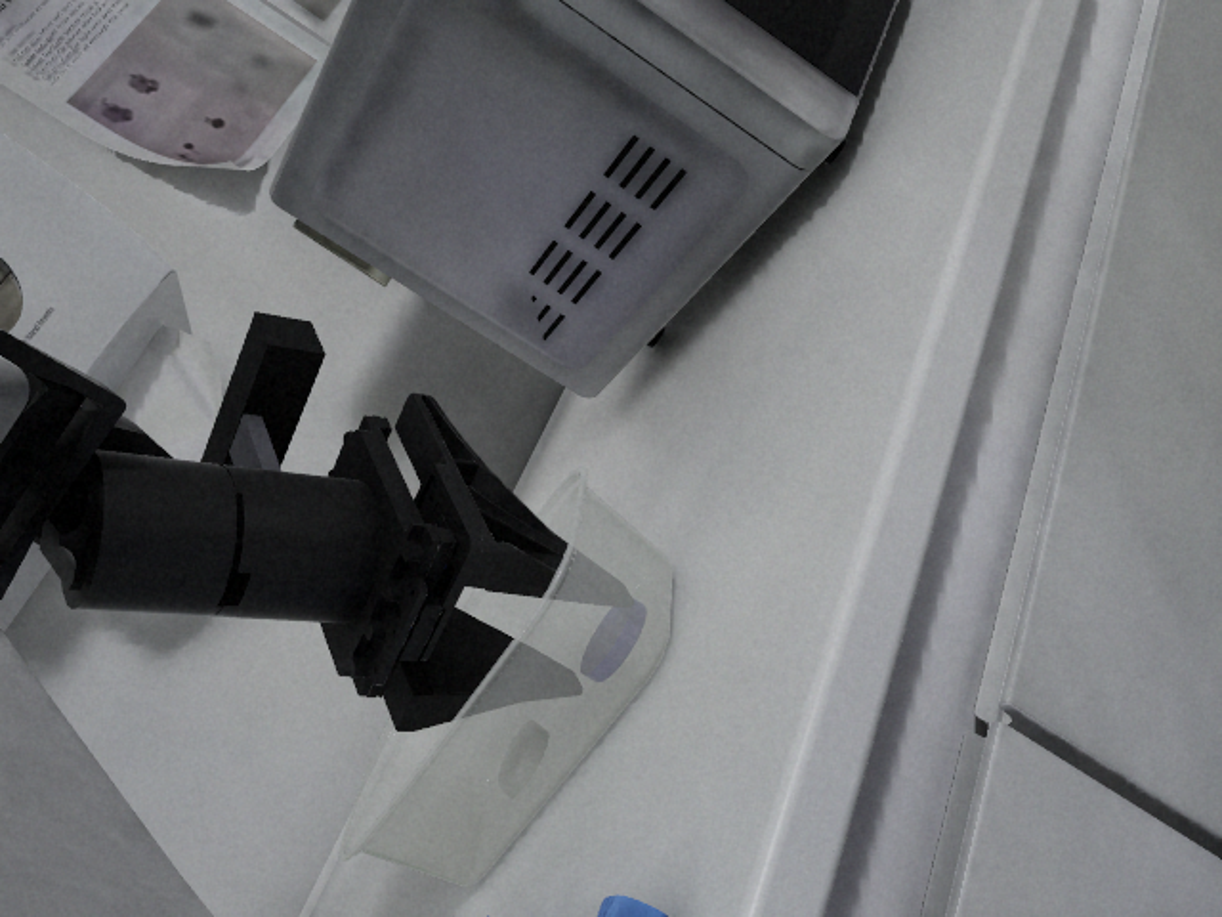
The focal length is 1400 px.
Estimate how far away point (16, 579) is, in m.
0.839
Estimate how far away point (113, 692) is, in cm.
87.3
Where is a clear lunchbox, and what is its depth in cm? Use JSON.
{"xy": [548, 694], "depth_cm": 53.0}
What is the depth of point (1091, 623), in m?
0.456
